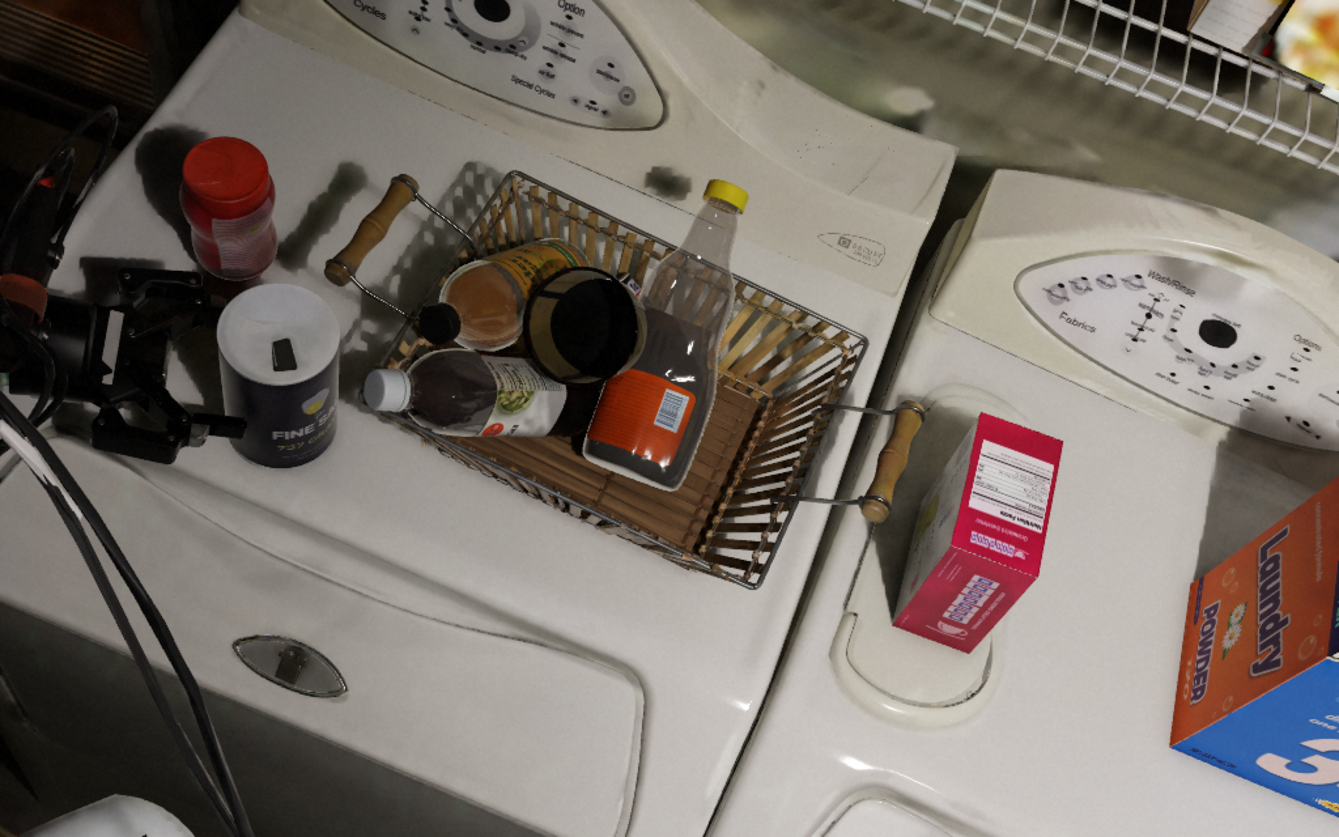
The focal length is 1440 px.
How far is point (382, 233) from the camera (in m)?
1.097
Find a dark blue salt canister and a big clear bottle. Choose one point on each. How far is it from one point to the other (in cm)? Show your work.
Dark blue salt canister: pixel (264, 386), depth ≈ 100.9 cm
Big clear bottle: pixel (642, 420), depth ≈ 111.7 cm
Gap across the image ≈ 26.3 cm
Depth gap = 111.7 - 100.9 = 10.8 cm
Straight-line distance = sqrt(gap across the image^2 + depth gap^2) = sqrt(26.3^2 + 10.8^2) = 28.4 cm
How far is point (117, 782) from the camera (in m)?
1.528
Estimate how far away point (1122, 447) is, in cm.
129.2
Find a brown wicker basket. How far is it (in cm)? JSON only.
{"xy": [689, 525], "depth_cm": 116.0}
